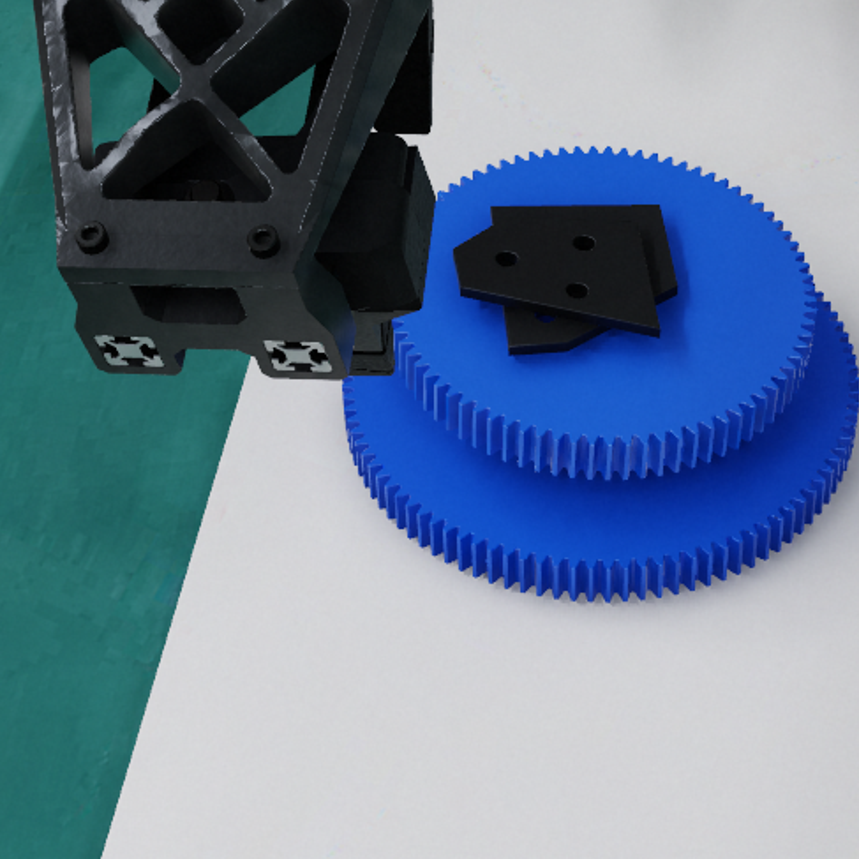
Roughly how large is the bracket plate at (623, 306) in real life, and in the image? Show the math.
True size ≈ 5.3 cm
Opposite edges: (464, 241), (650, 280)
Apparent size = sqrt((650 - 464)^2 + (280 - 241)^2) = 190 px
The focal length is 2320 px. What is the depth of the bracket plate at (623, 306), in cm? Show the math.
Depth = focal length * true size / apparent size = 2320 * 5.3 / 190 = 64.7 cm
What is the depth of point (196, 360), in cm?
72.1
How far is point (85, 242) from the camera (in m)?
0.38
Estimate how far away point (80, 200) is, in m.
0.38
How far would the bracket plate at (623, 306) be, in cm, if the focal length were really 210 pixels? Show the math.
Depth = focal length * true size / apparent size = 210 * 5.3 / 190 = 5.9 cm
